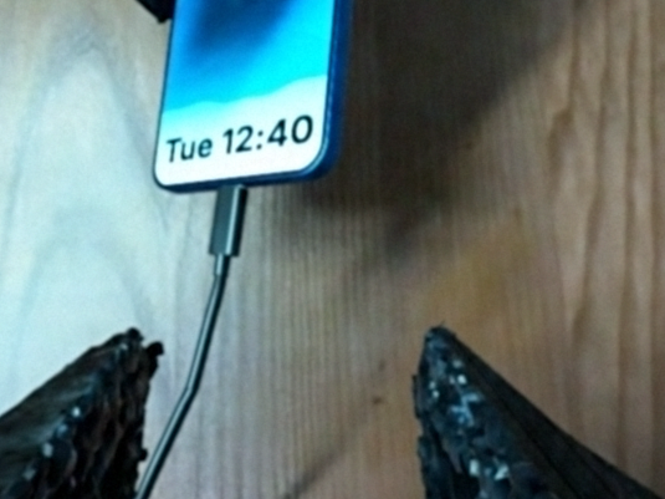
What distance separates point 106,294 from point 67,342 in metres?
0.03

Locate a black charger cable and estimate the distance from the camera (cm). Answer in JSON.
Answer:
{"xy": [178, 423], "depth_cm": 17.1}

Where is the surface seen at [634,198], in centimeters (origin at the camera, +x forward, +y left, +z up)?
(28.2, -13.7, 2.3)

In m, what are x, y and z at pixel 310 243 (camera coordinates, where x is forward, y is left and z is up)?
(0.272, 0.012, 0.003)

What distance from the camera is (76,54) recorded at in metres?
0.28

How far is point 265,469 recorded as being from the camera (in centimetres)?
25.5

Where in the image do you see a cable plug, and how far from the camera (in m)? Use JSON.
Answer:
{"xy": [223, 220], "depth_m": 0.184}

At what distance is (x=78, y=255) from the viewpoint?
0.27 m

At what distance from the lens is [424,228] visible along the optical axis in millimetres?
275

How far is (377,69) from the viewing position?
286 millimetres

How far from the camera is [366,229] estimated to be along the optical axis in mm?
274

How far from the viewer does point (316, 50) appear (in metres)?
0.17

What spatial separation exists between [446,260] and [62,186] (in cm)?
18.4

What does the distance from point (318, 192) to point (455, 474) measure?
7.83 inches

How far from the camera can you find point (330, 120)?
0.17 metres

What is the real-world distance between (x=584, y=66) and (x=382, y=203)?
117mm
